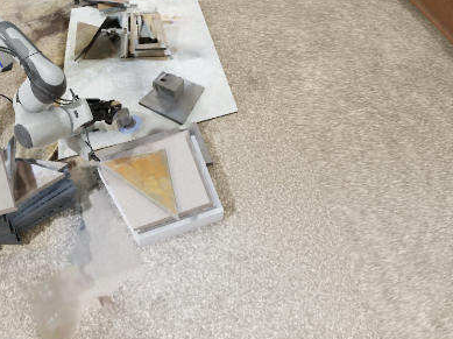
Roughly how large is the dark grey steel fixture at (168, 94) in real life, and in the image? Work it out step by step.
Real span: about 18.6 cm
Opposite edges: (152, 86), (194, 107)
Apparent span = sqrt((194 - 152)^2 + (107 - 86)^2) = 47 px
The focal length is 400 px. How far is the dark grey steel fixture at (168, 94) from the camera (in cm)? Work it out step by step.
Depth = focal length * real span / apparent span = 400 * 18.6 / 47 = 158.3 cm
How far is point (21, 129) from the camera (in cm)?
83.7
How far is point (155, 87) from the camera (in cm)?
147.5
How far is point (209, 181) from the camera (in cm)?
125.4
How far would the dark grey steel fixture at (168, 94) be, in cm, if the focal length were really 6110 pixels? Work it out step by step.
Depth = focal length * real span / apparent span = 6110 * 18.6 / 47 = 2418.0 cm
